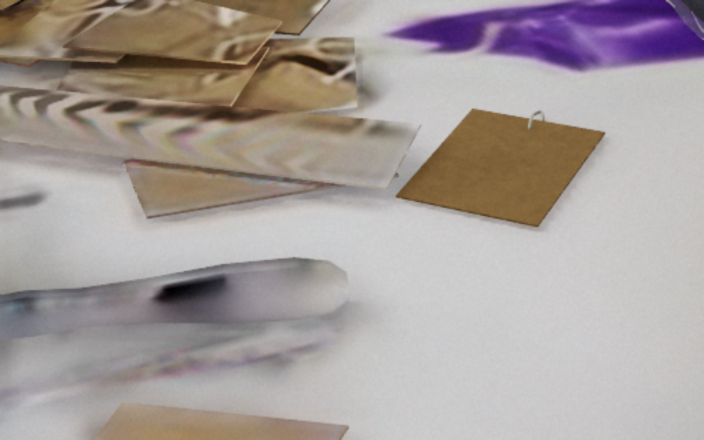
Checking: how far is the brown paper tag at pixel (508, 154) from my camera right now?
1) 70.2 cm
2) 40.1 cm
2) 40.1 cm
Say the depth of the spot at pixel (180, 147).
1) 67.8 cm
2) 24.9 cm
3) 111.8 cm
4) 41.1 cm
4) 41.1 cm
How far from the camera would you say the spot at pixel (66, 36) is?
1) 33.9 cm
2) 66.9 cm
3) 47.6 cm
3) 47.6 cm
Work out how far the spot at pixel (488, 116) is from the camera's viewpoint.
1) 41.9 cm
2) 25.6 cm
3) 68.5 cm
1) 41.9 cm
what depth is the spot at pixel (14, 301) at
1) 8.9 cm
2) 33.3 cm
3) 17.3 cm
2) 33.3 cm
